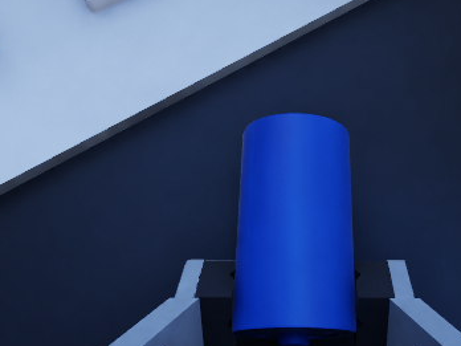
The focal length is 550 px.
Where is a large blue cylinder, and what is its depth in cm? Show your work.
Pixel: (281, 260)
Endpoints: (237, 230), (352, 230)
Size in the image = 352 - 237 = 115 px
Actual size ≈ 3.2 cm
Distance from the camera = focal length * actual size / size in the image = 550 * 3.2 / 115 = 15.3 cm
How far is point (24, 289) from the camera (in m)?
0.181
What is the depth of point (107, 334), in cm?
17.5
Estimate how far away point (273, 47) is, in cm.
22.2
